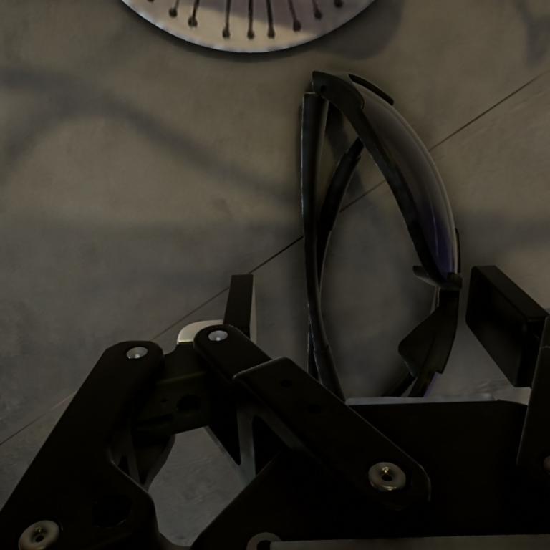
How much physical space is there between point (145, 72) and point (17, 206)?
62mm

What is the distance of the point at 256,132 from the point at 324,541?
0.120m

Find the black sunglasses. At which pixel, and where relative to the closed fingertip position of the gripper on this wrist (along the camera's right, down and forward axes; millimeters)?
(437, 221), offset (15, -18, -39)

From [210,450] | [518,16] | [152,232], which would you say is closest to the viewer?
[518,16]

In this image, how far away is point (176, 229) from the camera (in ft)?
0.553

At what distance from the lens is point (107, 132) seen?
156 millimetres

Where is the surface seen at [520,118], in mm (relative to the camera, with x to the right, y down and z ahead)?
(75, -48, 153)

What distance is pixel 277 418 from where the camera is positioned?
0.282 feet

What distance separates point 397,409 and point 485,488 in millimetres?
21

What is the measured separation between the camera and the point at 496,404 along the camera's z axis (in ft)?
0.314

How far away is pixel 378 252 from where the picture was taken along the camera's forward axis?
0.171 meters

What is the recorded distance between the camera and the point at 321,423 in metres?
0.082

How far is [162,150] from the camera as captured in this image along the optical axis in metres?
0.158

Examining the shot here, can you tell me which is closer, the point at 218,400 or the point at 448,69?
the point at 218,400

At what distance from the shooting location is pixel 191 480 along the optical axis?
0.214 meters

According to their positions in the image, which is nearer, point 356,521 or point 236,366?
point 356,521

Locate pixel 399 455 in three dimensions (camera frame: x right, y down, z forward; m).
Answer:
(0.019, 0.027, 0.075)
